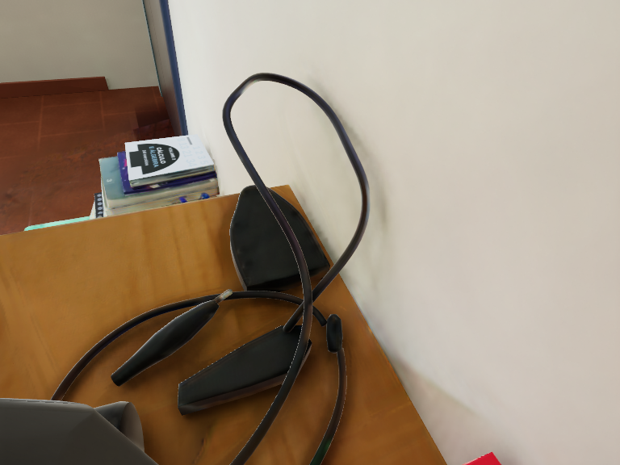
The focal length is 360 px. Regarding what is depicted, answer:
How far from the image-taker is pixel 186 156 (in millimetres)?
697

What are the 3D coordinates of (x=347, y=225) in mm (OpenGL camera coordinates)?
(24, 4, -231)

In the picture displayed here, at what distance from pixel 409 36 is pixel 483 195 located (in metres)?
0.07

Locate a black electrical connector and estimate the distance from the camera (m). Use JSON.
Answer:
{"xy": [288, 349], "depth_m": 0.200}

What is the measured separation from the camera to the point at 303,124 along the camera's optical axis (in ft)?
0.85

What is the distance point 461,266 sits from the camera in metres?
0.14

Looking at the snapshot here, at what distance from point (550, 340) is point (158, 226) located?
0.816ft

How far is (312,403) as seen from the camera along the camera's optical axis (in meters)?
0.20

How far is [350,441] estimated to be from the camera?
0.19 m

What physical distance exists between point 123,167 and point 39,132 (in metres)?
1.18

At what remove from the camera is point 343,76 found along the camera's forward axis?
0.20 meters

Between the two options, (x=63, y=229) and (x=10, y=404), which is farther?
(x=63, y=229)

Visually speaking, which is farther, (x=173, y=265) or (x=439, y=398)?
(x=173, y=265)

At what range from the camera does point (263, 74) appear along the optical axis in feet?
0.71

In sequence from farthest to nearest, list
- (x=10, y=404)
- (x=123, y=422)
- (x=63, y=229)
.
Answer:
(x=63, y=229), (x=123, y=422), (x=10, y=404)

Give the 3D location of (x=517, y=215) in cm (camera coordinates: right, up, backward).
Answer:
(6.7, 0.6, -11.6)

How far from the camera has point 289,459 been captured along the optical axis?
7.02 inches

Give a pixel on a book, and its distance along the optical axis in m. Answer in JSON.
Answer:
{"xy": [176, 160], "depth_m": 0.685}

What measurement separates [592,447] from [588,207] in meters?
0.07
